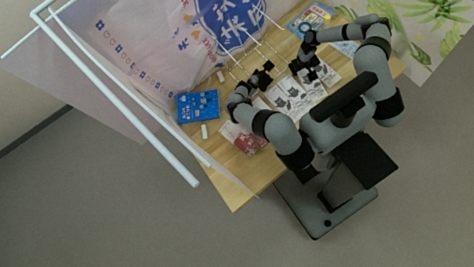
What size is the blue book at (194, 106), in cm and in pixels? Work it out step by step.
Real size ~ 21.9 cm
Endpoints: (177, 109), (218, 103)
Size in the image = sqrt((218 - 177)**2 + (109 - 103)**2) = 41 px
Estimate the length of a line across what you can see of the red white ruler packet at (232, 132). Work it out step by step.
Real size ~ 23.1 cm
Endpoints: (219, 123), (256, 151)
Size in the image = sqrt((256 - 219)**2 + (151 - 123)**2) = 46 px
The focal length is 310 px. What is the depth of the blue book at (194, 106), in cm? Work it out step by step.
Distance = focal length * real size / size in the image = 310 * 21.9 / 41 = 165.6 cm
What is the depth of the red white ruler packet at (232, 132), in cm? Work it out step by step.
Distance = focal length * real size / size in the image = 310 * 23.1 / 46 = 155.7 cm
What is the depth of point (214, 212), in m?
2.125
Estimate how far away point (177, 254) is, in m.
2.083
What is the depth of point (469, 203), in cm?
182.0
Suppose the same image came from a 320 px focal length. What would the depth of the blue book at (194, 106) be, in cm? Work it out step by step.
Distance = focal length * real size / size in the image = 320 * 21.9 / 41 = 170.9 cm
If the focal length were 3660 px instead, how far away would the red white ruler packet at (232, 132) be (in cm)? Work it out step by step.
Distance = focal length * real size / size in the image = 3660 * 23.1 / 46 = 1838.0 cm
